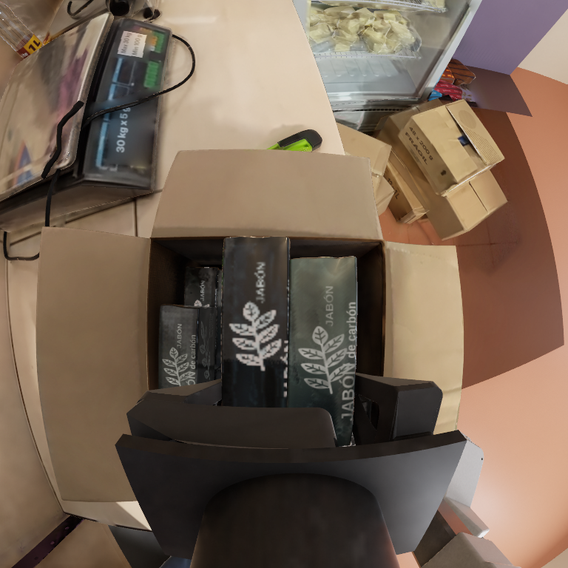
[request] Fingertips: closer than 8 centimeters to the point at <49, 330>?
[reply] nope
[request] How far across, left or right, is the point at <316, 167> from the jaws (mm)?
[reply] right: 26 millimeters
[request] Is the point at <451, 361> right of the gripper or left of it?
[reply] right
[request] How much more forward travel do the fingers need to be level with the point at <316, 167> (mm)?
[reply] 97 millimeters
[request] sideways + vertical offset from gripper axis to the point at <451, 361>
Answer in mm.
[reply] right: 148 millimeters; down: 17 millimeters
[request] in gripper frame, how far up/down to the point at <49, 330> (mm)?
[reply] up: 25 millimeters
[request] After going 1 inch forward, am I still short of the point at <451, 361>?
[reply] yep
